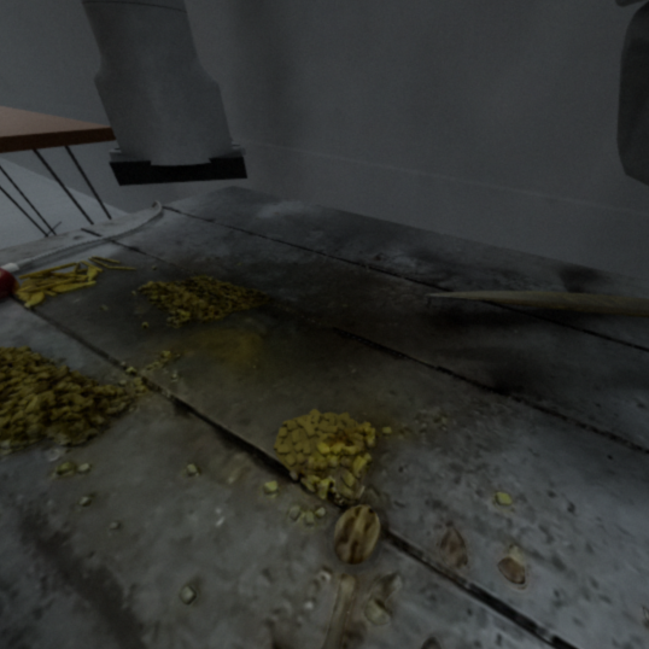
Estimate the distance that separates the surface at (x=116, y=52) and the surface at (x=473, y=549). About 58.1 centimetres
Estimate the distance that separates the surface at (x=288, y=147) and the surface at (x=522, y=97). About 42.1 centimetres
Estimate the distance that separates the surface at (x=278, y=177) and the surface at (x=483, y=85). About 43.1 centimetres
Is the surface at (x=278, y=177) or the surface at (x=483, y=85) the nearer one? The surface at (x=483, y=85)
